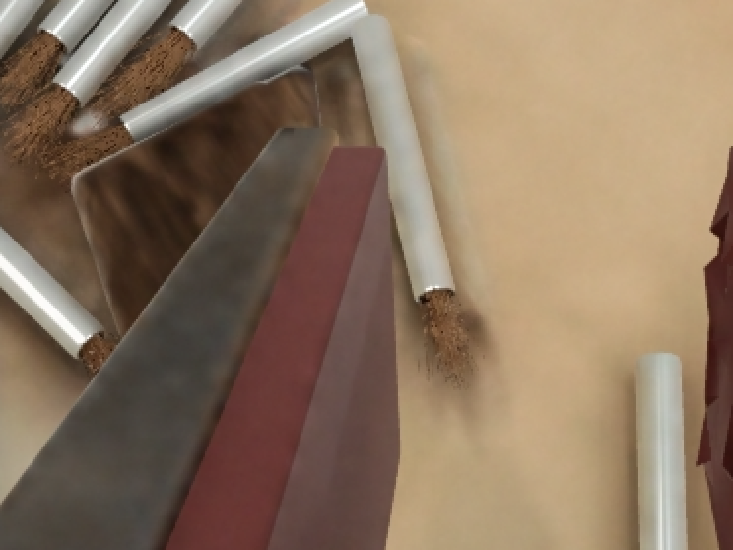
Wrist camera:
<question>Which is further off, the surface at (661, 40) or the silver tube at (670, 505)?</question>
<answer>The surface at (661, 40).</answer>
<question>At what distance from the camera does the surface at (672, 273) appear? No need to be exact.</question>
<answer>12 cm.</answer>
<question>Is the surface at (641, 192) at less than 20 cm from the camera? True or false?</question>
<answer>True.</answer>
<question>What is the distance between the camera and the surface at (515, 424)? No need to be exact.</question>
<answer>12 cm.</answer>
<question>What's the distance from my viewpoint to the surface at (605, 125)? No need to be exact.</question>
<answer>13 cm.</answer>
